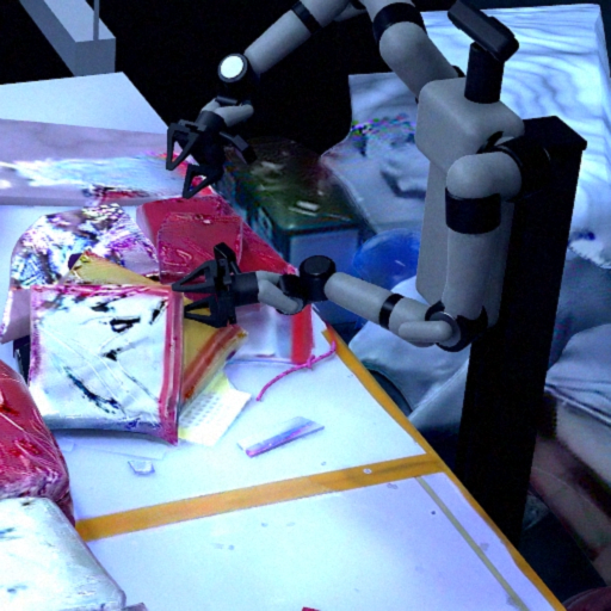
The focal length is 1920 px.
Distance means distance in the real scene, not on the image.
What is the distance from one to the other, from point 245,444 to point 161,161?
40.01 inches

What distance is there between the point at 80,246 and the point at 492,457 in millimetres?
849

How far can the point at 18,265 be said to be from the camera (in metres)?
3.429

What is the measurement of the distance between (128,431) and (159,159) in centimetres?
98.4

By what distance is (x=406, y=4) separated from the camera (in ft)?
10.765

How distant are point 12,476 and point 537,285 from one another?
108.8 centimetres

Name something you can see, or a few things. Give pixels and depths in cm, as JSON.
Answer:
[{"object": "thin rectangular block", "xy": [272, 434], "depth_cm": 318.7}, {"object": "pink cord", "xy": [313, 359], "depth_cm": 339.0}]

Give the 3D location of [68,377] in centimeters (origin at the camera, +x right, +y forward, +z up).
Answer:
(-38.9, 316.1, -11.9)

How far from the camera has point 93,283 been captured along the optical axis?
3.370 meters

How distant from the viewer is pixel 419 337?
3163 mm

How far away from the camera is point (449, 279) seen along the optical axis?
3105 mm

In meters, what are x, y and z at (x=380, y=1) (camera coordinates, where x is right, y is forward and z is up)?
(0.128, 3.314, 0.523)

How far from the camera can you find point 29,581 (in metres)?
2.543

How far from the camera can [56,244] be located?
349.9 centimetres

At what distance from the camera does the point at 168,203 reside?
11.936ft

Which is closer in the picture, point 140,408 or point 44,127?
point 140,408

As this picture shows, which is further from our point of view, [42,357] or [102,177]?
[102,177]

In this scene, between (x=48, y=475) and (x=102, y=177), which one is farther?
(x=102, y=177)
